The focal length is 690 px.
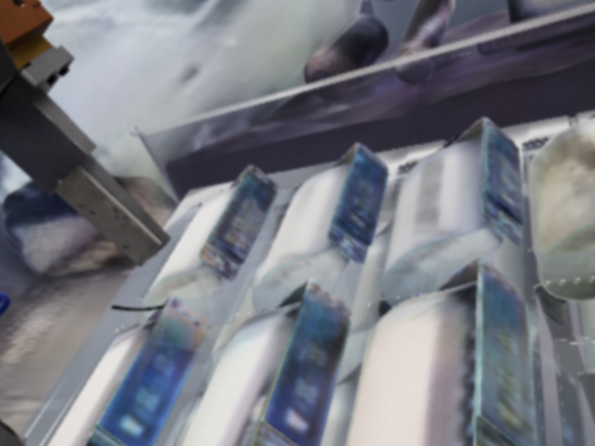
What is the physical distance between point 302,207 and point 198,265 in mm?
49

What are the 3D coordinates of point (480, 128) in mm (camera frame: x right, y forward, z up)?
(68, 273, 35)

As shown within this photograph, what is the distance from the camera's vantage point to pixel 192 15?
39.8cm

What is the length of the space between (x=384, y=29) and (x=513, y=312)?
29.2cm

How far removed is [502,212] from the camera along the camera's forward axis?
224mm

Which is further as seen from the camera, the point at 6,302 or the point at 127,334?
the point at 6,302

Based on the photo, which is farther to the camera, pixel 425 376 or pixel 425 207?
pixel 425 207

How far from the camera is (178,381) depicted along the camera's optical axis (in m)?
0.206

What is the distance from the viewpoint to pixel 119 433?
0.596ft

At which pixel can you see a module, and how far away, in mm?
(454, 229), 225 mm

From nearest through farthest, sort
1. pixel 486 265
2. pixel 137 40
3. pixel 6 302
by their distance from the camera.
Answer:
pixel 486 265
pixel 137 40
pixel 6 302

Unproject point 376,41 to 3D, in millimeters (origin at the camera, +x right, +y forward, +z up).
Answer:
(47, 432, 109)

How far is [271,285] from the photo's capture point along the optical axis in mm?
249

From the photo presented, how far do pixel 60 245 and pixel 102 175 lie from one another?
235 millimetres

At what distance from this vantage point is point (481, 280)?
18.4 centimetres

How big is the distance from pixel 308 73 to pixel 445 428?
0.975ft

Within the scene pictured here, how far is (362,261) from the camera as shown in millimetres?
235

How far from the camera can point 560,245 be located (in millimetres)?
216
